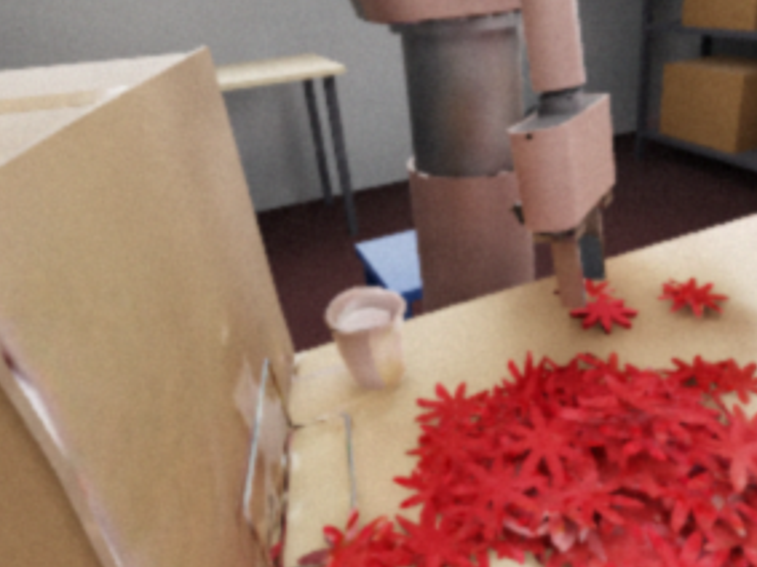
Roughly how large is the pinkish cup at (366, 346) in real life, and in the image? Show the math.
Actual size ≈ 9.1 cm
Opposite edges: (366, 286), (366, 387)
Size in the image = 387 − 286 = 101 px
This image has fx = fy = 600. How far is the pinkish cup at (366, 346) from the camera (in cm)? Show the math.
Distance from the camera = focal length × actual size ÷ size in the image = 600 × 9.1 ÷ 101 = 54.1 cm
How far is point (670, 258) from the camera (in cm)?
70.9
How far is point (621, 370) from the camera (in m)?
0.527
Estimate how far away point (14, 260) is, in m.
0.179
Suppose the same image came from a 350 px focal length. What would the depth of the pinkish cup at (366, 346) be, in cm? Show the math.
Distance from the camera = focal length × actual size ÷ size in the image = 350 × 9.1 ÷ 101 = 31.5 cm
